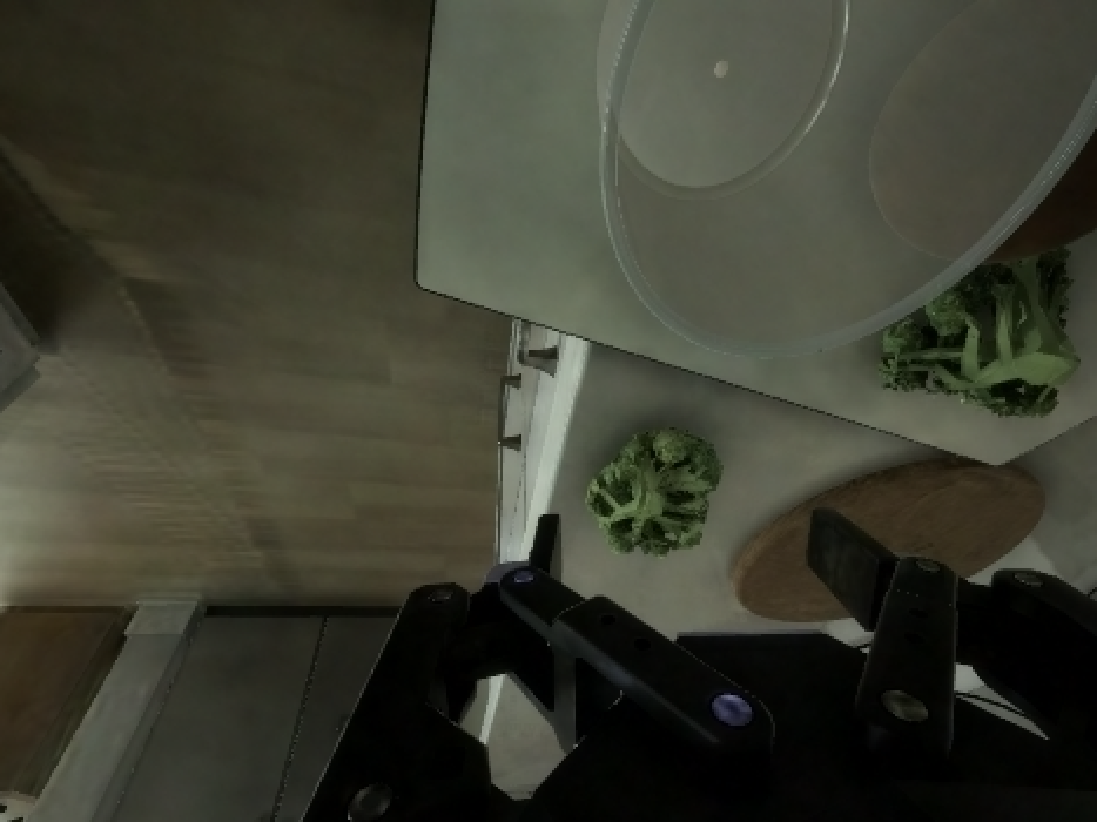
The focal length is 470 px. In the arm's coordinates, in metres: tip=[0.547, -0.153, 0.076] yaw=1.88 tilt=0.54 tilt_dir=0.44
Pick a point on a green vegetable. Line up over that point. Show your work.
Green vegetable: at (684, 470)
Where the gripper would land: (660, 458)
Offset right in the picture ~ 0.009 m
Offset up in the picture ~ -0.004 m
Picture right, in the arm's axes = (cos(yaw), sin(yaw)) = (cos(1.88), sin(1.88)) = (-0.304, 0.953)
Picture up, in the arm's axes = (-sin(yaw), cos(yaw)) = (-0.953, -0.304)
Move = offset right * picture right + offset up * picture up = 0.009 * (-0.304, 0.953) + (-0.004) * (-0.953, -0.304) = (0.001, 0.010) m
Target = tip + move = (0.547, -0.153) + (0.001, 0.010) = (0.548, -0.143) m
Distance to move = sqrt(0.001**2 + 0.010**2) = 0.010 m
Lined up before the move (within 0.02 m)? 0.010 < 0.02, so yes
